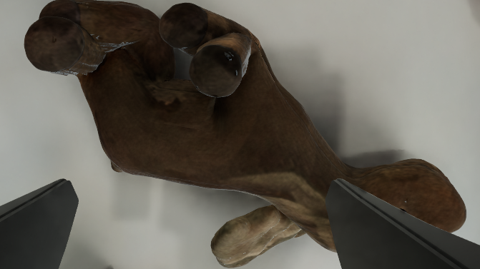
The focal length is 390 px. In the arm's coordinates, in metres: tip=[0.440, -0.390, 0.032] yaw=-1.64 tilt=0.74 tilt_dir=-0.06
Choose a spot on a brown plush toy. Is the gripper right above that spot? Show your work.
Brown plush toy: pixel (109, 53)
Where the gripper would land: (207, 154)
Gap right in the image: about -0.051 m
Gap up in the image: about 0.048 m
Image right, in the arm's axes = (cos(yaw), sin(yaw)) = (cos(-1.64), sin(-1.64)) = (-0.069, -0.998)
Image up, in the arm's axes = (-sin(yaw), cos(yaw)) = (0.998, -0.069)
Move = gap right * image right + gap up * image up = -0.051 * (-0.069, -0.998) + 0.048 * (0.998, -0.069) = (0.051, 0.048) m
New position = tip + move = (0.440, -0.390) + (0.051, 0.048) = (0.491, -0.342) m
Distance to move = sqrt(0.051^2 + 0.048^2) = 0.070 m
Lined up (within 0.02 m)? 0.070 >= 0.02, so no
